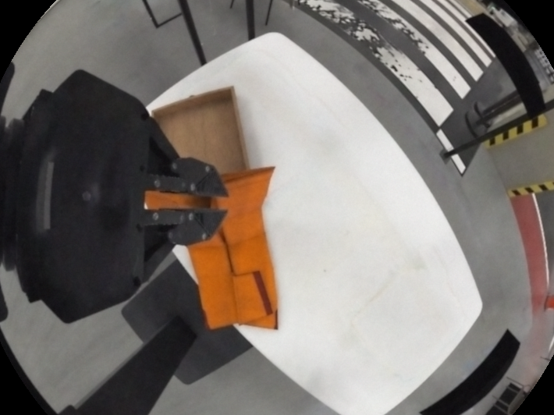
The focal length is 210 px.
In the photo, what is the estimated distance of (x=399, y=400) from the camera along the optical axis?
40.0cm

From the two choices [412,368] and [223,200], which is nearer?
[223,200]

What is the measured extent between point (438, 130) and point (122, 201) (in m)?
2.00

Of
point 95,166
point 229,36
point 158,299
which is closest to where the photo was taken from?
point 95,166

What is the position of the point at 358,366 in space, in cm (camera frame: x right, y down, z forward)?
(21.1, 41.2, 41.5)

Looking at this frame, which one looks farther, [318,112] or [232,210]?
[318,112]

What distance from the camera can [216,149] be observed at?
1.492ft

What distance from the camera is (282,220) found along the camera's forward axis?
0.45 metres

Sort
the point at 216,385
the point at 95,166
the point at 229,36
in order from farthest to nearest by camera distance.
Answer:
the point at 229,36 → the point at 216,385 → the point at 95,166

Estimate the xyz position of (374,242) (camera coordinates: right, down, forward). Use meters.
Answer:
(0.226, 0.080, 0.452)

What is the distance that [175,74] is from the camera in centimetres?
128.0

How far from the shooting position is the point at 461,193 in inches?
50.60

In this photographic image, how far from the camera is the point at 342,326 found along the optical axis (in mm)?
427

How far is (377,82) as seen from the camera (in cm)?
134.3

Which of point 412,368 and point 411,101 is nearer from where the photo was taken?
point 412,368

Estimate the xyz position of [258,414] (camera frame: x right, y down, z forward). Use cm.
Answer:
(-14.5, 153.9, 104.2)

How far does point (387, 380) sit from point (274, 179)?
649 mm

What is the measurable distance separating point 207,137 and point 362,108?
1.308ft

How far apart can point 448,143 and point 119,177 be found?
2031 mm

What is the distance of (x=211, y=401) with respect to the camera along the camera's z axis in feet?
3.41

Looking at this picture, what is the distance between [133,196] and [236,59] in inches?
23.31

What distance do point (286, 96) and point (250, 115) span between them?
0.345 ft

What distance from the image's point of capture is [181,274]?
0.88m
